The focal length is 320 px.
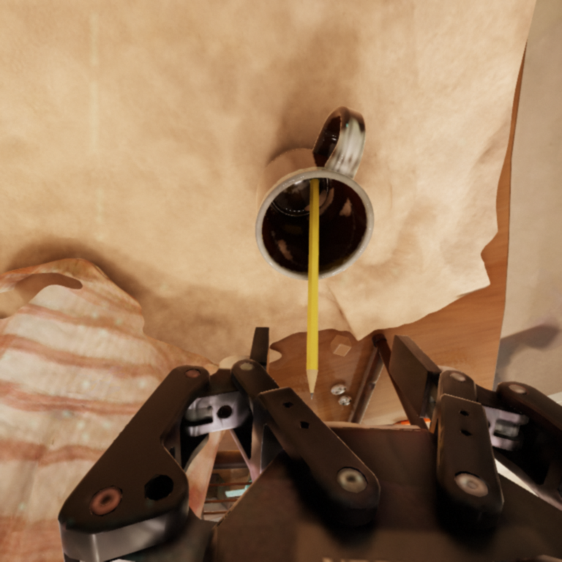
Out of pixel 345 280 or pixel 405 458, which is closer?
pixel 405 458

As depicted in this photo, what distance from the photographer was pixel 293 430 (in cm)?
8.0

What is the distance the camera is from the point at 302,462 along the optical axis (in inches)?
2.86

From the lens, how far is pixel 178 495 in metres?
0.07

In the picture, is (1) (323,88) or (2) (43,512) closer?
(2) (43,512)

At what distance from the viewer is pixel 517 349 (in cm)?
162.2

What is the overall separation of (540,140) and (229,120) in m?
1.22

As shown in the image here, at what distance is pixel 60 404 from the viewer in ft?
0.69

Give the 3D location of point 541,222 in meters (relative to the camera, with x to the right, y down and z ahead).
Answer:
(0.982, -0.220, 1.203)

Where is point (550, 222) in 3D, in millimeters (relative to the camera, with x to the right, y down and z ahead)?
(1019, -223, 1204)

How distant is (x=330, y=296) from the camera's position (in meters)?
0.34

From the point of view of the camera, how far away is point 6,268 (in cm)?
28.2

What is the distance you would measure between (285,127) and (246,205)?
7.0 cm

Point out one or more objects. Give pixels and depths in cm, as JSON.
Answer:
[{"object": "yellow pencil", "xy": [314, 189], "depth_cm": 24.1}]

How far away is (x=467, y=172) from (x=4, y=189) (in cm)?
37.3

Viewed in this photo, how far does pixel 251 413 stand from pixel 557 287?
1.77 meters

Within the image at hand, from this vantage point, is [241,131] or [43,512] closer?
[43,512]

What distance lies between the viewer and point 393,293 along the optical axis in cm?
32.5
